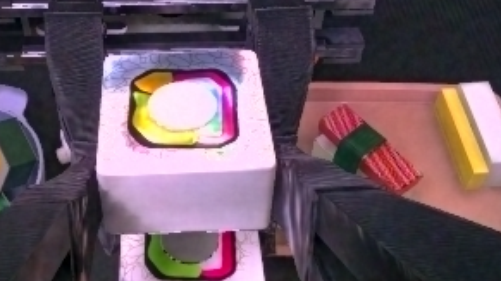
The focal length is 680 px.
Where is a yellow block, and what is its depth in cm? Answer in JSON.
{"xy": [472, 178], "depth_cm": 47.1}
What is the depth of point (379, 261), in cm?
9.6
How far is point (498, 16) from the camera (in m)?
0.599
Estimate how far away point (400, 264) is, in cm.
8.8
